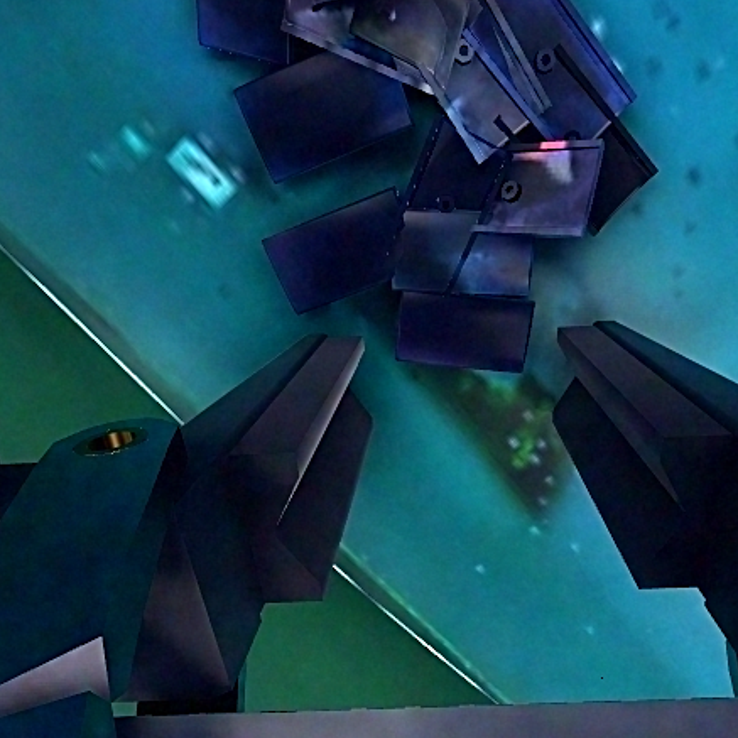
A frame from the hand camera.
Judging by the image, how wide do you think the small rectangular plate at 492,326 is? -> ~0.015 metres
length the small rectangular plate at 492,326 please -> ~0.028 metres
Find the distance between the small rectangular plate at 492,326 and the camera. -> ~0.102 metres
